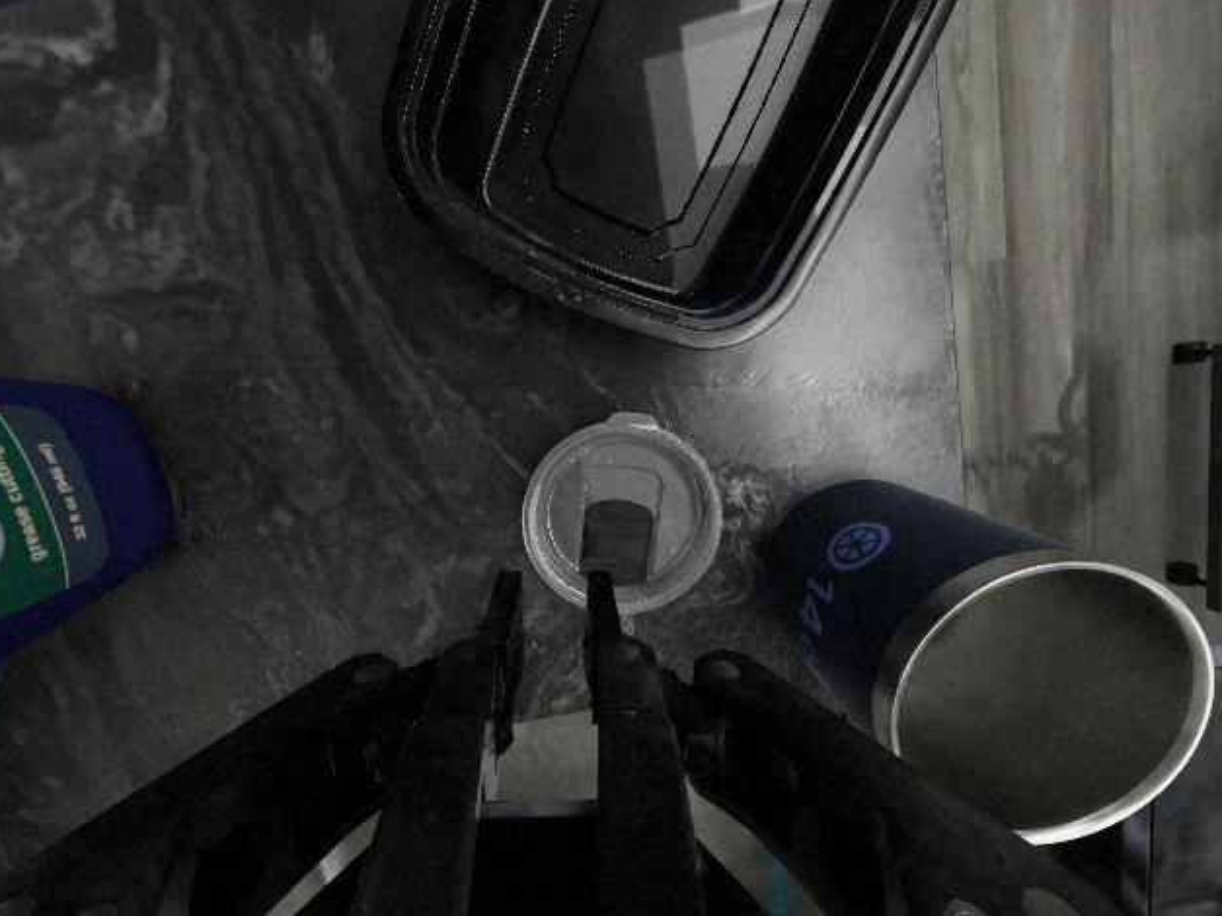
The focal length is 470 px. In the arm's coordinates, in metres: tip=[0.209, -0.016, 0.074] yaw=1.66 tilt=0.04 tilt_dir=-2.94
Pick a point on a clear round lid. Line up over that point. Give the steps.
Clear round lid: pixel (636, 525)
Spot straight below the gripper: (560, 521)
Offset right in the picture ≈ 0.035 m
Offset up in the picture ≈ -0.002 m
Picture right, in the arm's axes = (cos(yaw), sin(yaw)) = (cos(1.66), sin(1.66)) = (-0.089, 0.996)
Picture up, in the arm's axes = (-sin(yaw), cos(yaw)) = (-0.996, -0.089)
Move = offset right · picture right + offset up · picture up = 0.035 · (-0.089, 0.996) + (-0.002) · (-0.996, -0.089) = (-0.001, 0.035) m
New position = tip + move = (0.209, -0.016) + (-0.001, 0.035) = (0.208, 0.019) m
Distance to move = √((-0.001)² + 0.035²) = 0.035 m
Lined up to begin with (within 0.02 m)? 0.035 ≥ 0.02, so no
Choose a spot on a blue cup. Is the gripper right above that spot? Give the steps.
Blue cup: pixel (1092, 679)
Spot straight below the gripper: (560, 521)
Offset right in the picture ≈ 0.180 m
Offset up in the picture ≈ -0.033 m
Picture right, in the arm's axes = (cos(yaw), sin(yaw)) = (cos(1.66), sin(1.66)) = (-0.089, 0.996)
Picture up, in the arm's axes = (-sin(yaw), cos(yaw)) = (-0.996, -0.089)
Move = offset right · picture right + offset up · picture up = 0.180 · (-0.089, 0.996) + (-0.033) · (-0.996, -0.089) = (0.017, 0.182) m
New position = tip + move = (0.209, -0.016) + (0.017, 0.182) = (0.226, 0.166) m
Distance to move = √(0.017² + 0.182²) = 0.183 m
Lined up (within 0.02 m)? 0.183 ≥ 0.02, so no
